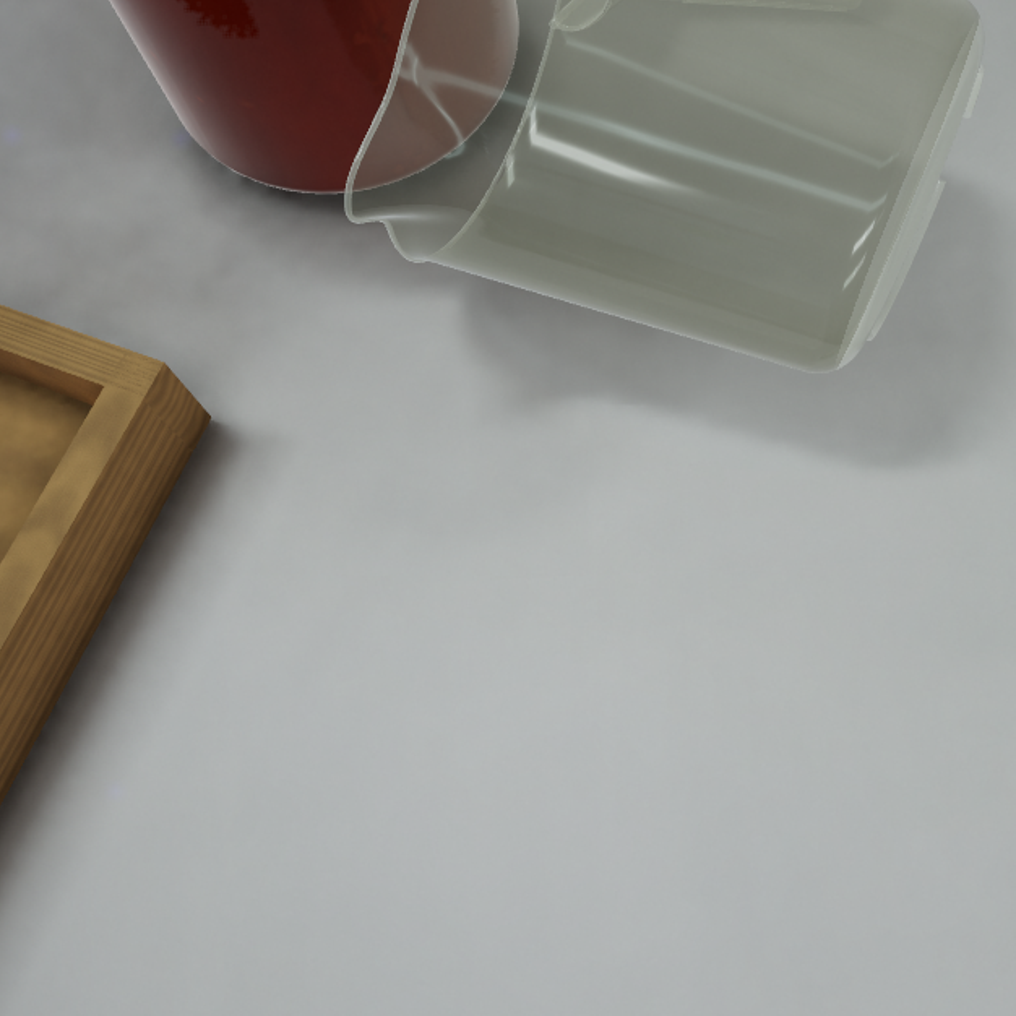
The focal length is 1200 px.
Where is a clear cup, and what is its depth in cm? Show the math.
Position in the image: (588, 20)
Edge pixels: (407, 13), (939, 196)
Apparent size = sqrt((939 - 407)**2 + (196 - 13)**2) = 563 px
Real size ~ 8.6 cm
Distance from the camera = focal length * real size / apparent size = 1200 * 8.6 / 563 = 18.3 cm
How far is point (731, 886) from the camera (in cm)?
20.2
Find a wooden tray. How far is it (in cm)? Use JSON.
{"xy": [93, 541], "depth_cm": 21.4}
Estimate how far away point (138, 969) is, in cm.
20.2
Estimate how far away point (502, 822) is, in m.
0.208
